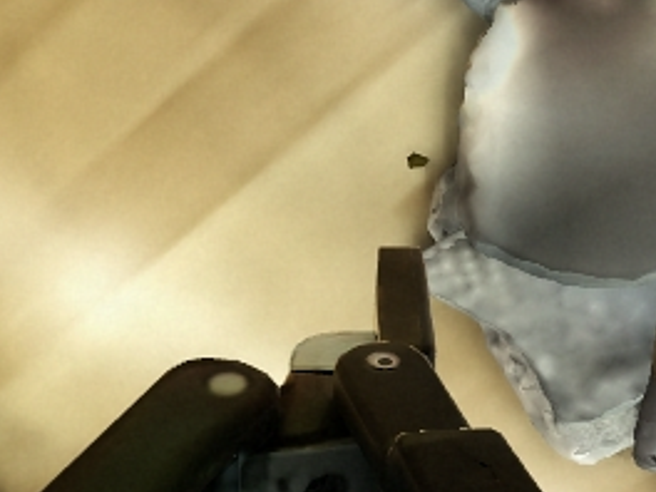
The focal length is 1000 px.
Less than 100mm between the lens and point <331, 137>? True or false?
False.
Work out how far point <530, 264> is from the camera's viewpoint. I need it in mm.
The depth is 225mm.
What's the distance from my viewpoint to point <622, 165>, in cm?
Approximately 20.8cm.
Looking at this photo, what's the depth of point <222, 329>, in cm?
Somewhere near 24.7cm.
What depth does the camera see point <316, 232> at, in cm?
23.3cm from the camera.
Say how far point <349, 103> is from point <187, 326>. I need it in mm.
About 70mm, straight-line.
